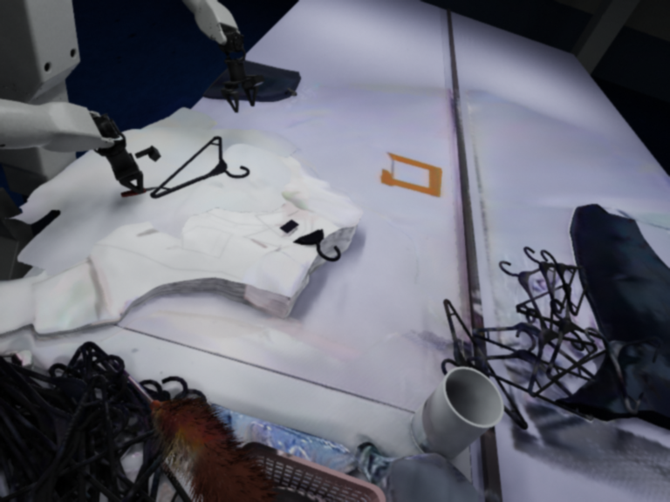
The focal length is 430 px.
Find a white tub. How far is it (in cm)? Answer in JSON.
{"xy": [447, 427], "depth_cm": 100.7}
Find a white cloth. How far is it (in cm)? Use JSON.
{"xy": [263, 259], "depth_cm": 124.8}
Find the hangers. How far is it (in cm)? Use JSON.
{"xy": [544, 339], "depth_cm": 142.4}
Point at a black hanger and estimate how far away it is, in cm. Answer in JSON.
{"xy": [222, 166], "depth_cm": 149.2}
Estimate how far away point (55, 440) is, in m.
0.872
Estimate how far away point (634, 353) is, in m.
1.512
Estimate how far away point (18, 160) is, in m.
1.396
